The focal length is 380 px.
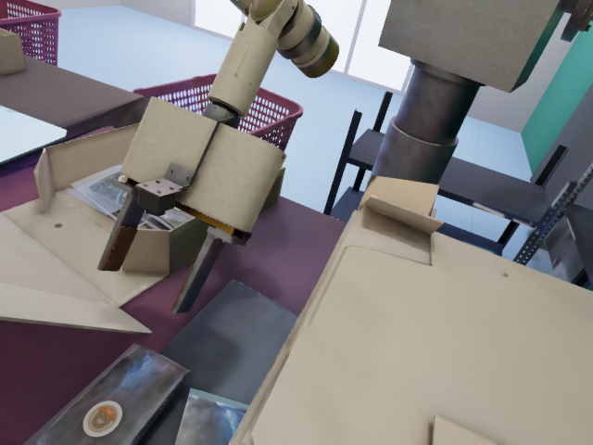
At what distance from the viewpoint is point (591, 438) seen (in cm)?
27.6

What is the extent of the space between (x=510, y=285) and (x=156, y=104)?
1.417ft

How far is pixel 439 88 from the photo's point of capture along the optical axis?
741 mm

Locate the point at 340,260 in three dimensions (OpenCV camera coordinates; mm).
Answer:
(45, 39, 391)

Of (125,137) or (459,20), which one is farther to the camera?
(125,137)

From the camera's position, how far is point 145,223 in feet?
2.278

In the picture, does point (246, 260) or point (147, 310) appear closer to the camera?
point (147, 310)

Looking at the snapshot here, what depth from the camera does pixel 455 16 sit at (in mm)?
667

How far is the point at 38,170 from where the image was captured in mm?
625

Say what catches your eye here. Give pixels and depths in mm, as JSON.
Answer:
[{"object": "pink plastic basket", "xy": [286, 121], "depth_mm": 1262}]

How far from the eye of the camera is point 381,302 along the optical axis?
1.144 ft

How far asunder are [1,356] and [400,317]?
0.470 meters

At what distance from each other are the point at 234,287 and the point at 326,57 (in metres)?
0.349

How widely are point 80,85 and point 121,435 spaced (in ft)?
3.276

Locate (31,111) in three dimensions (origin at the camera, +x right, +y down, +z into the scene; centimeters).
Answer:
(-61.1, -25.6, 88.3)

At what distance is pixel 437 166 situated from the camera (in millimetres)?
831

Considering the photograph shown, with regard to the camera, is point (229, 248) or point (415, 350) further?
point (229, 248)

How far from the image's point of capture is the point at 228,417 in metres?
0.409
